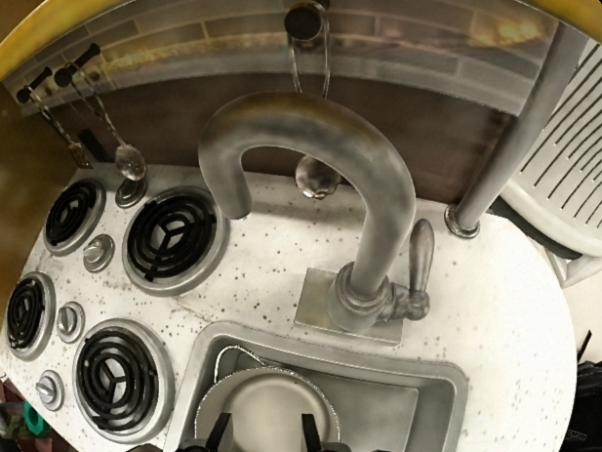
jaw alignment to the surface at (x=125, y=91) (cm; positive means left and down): +16.0, -27.6
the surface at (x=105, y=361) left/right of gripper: left
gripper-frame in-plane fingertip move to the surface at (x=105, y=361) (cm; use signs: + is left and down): +17.3, +1.0
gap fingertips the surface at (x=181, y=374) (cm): 12.8
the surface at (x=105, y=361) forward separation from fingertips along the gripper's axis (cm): 10.3
